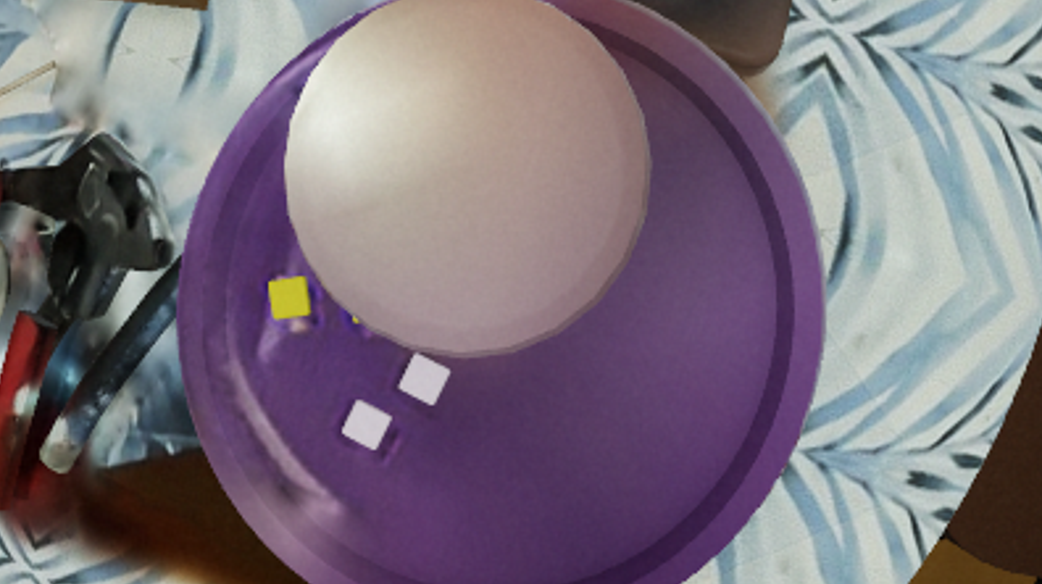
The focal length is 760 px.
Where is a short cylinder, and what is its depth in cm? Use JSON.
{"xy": [453, 151], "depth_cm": 16.1}
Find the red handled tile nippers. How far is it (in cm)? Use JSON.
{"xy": [124, 222], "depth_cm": 29.6}
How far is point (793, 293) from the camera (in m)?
0.197
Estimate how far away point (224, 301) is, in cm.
23.0
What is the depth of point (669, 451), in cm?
20.7
